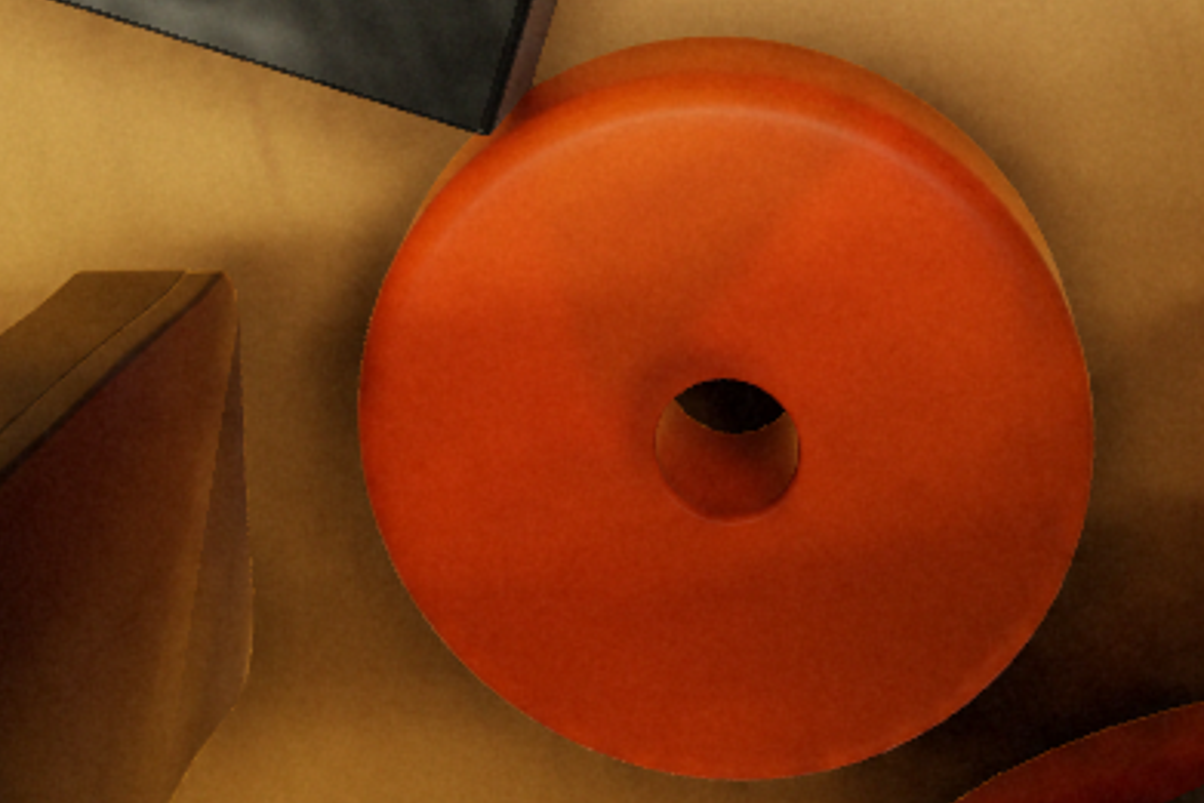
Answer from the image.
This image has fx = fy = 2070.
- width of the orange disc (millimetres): 39
